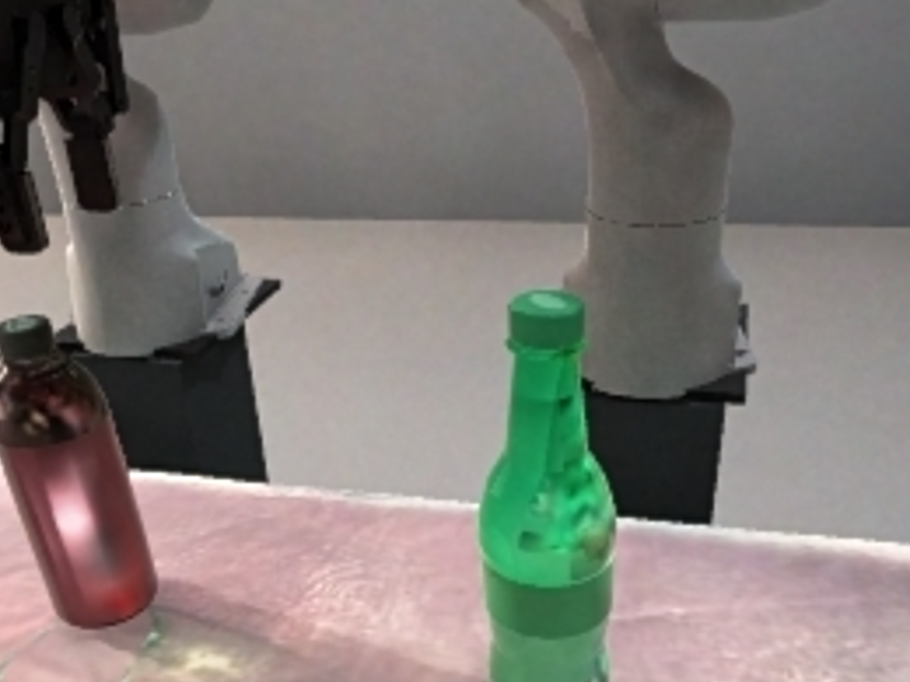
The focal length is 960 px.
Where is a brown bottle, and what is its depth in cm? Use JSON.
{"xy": [82, 484], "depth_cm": 53.3}
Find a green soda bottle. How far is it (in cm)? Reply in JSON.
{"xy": [533, 571], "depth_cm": 41.4}
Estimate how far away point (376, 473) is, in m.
2.125
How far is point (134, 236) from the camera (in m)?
0.892
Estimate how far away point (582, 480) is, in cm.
40.7
